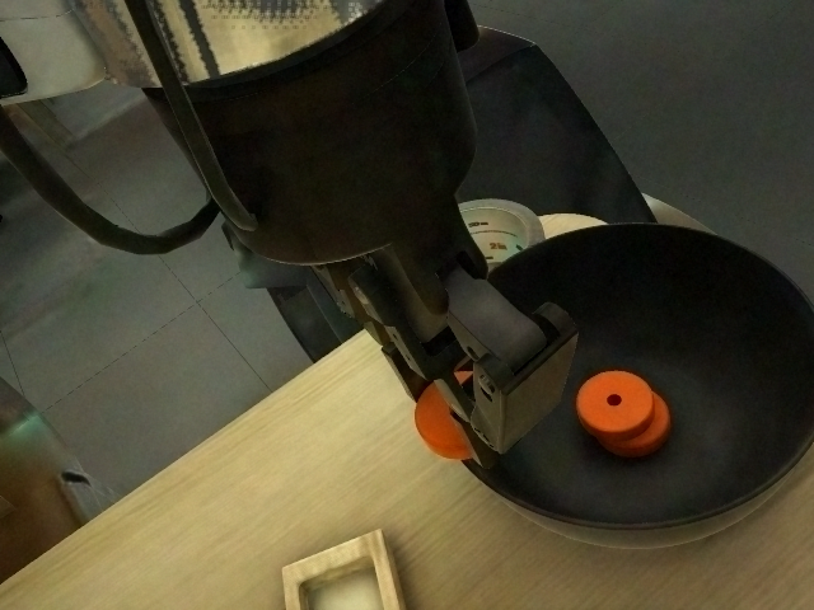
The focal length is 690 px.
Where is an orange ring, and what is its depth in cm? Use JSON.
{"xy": [626, 412], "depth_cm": 33.5}
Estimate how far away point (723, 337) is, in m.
0.355
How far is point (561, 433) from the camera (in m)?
0.362
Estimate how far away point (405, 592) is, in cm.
33.3
